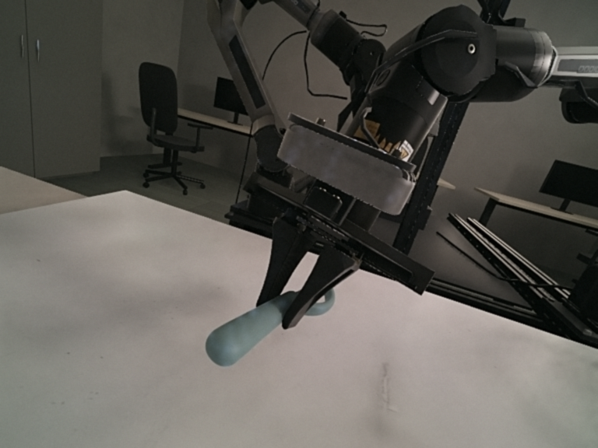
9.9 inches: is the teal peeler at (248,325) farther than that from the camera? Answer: No.
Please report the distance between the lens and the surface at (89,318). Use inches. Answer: 10.4 inches.
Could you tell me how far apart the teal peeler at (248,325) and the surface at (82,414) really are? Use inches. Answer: 4.8 inches.
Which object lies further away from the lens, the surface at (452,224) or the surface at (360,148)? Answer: The surface at (452,224).
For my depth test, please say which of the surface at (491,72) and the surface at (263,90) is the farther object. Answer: The surface at (263,90).
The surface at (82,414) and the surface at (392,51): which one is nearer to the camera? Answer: The surface at (82,414).
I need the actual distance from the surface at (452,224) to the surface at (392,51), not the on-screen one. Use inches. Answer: 40.9 inches.
